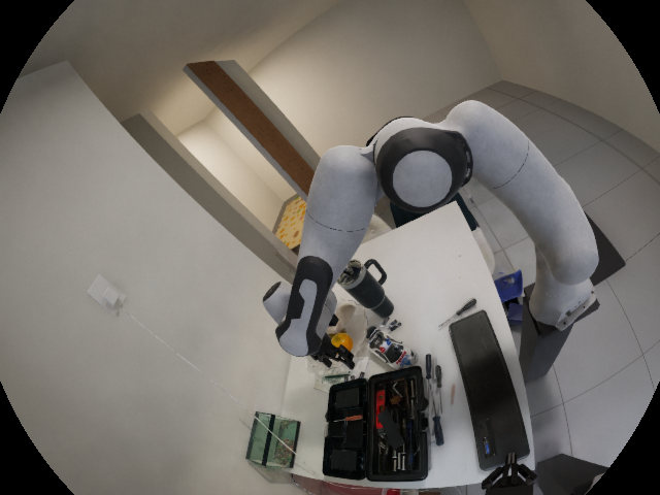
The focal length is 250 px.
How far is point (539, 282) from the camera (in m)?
0.42
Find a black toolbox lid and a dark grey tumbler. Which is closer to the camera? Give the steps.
Black toolbox lid: pixel (351, 443), depth ~ 54.5 cm
Dark grey tumbler: pixel (368, 294), depth ~ 77.6 cm
Comparison: 54.5 < 77.6
Closer to the camera: black toolbox lid
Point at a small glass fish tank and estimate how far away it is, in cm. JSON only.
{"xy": [285, 428], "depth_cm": 70.1}
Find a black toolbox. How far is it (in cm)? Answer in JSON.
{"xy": [373, 471], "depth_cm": 43.1}
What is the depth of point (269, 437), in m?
0.64
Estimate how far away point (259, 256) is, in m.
2.43
